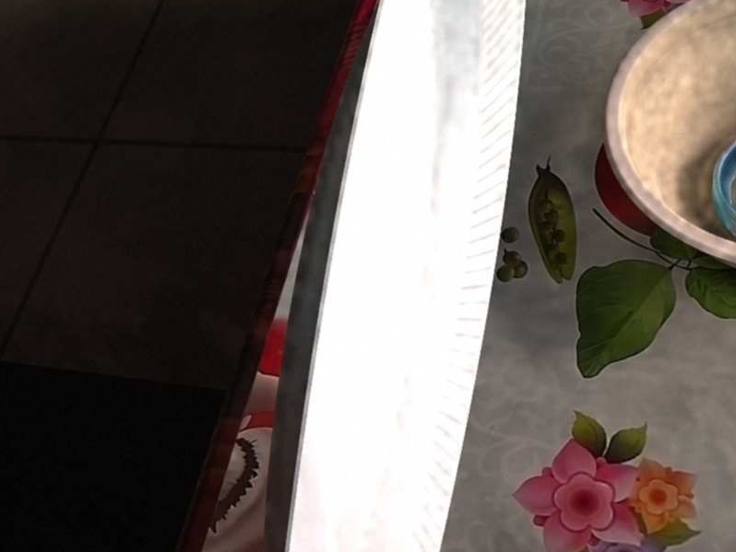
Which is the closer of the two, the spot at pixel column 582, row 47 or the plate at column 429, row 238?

The plate at column 429, row 238.

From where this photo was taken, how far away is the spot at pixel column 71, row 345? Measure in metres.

Around 1.347 m.

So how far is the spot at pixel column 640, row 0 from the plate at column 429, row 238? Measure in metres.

Around 0.301 m.

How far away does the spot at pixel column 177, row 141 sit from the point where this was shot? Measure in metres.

Around 1.500 m.

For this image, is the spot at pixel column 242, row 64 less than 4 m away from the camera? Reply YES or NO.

YES.

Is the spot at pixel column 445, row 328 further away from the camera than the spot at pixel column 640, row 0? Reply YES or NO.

NO.

